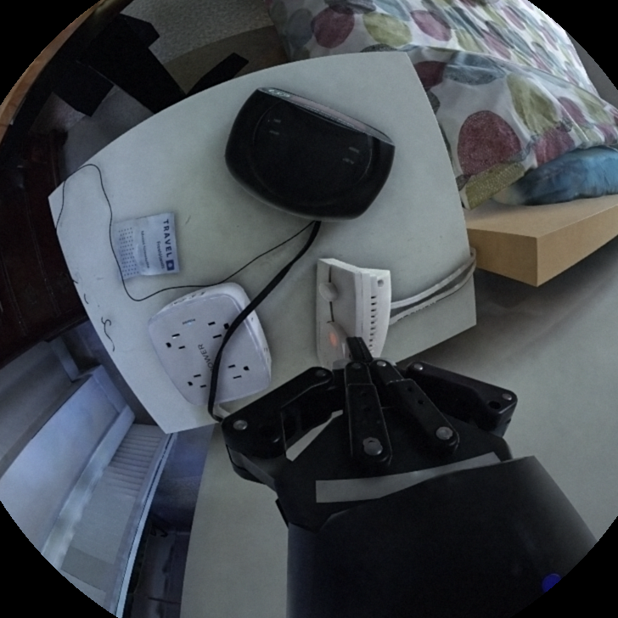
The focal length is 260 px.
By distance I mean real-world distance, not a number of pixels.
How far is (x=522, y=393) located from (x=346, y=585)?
306mm

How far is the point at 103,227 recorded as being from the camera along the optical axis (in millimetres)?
202

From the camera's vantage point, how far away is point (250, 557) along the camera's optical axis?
0.15 metres

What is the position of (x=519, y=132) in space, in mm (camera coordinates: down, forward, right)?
(-264, 222, 316)

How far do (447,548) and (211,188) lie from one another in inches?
10.32

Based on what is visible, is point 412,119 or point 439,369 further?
point 412,119

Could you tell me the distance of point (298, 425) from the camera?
0.341 feet

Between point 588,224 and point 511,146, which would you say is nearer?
point 588,224

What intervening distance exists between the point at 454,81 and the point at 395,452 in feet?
1.60

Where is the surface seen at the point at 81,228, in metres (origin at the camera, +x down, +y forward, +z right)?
(-0.088, 0.197, -0.258)

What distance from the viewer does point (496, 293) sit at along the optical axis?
424 mm

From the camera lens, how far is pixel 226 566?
13.9 cm

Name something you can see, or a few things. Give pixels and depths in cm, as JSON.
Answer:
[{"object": "small wipe sachet", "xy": [134, 238], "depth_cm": 20.8}, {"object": "black power cable", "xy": [277, 280], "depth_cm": 21.0}]

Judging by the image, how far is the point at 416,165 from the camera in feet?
0.72

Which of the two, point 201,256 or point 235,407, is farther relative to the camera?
point 235,407

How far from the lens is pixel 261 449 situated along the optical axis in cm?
7.5

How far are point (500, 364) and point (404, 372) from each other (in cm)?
25.0

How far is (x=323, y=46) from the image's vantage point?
0.39 m
